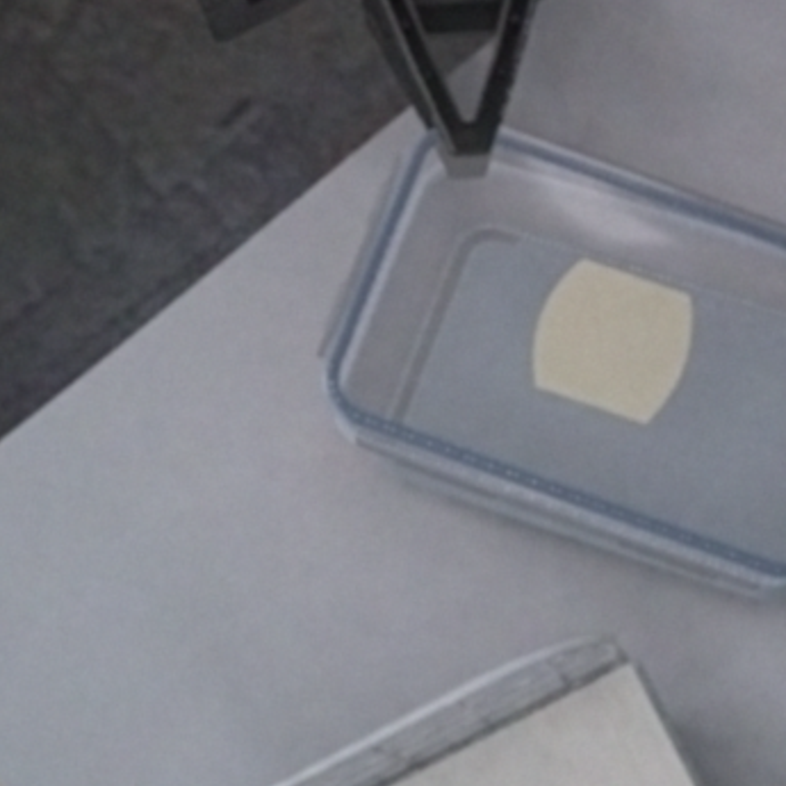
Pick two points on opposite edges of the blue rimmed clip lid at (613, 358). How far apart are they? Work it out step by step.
True size ≈ 13.2 cm
Endpoints: (555, 521), (677, 184)
Apparent size = √((677 − 555)² + (521 − 184)²) = 358 px
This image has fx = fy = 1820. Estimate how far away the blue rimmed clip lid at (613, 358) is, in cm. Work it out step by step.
Distance from the camera = focal length × true size ÷ apparent size = 1820 × 13.2 ÷ 358 = 67.1 cm
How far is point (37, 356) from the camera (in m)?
1.459
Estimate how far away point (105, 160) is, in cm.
149.9
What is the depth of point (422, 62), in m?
0.651
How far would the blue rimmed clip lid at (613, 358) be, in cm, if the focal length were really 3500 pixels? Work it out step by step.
Distance from the camera = focal length × true size ÷ apparent size = 3500 × 13.2 ÷ 358 = 129.1 cm
